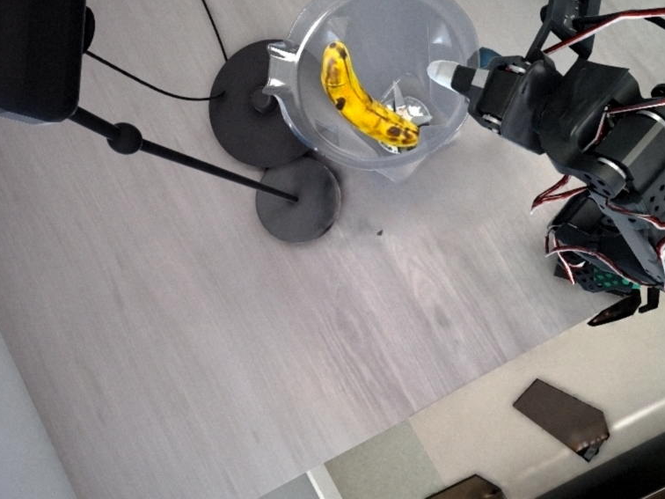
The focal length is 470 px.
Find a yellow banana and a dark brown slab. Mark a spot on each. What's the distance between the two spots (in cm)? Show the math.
Yellow banana: at (356, 106), depth ≈ 51.8 cm
Dark brown slab: at (586, 424), depth ≈ 124.9 cm
Offset across the image ≈ 83.6 cm
Depth offset = 124.9 - 51.8 = 73.1 cm
Total distance = √(offset across the image² + depth offset²) = √(83.6² + 73.1²) = 111.1 cm
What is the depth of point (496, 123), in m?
0.310
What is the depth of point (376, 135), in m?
0.555
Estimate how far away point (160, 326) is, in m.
0.681
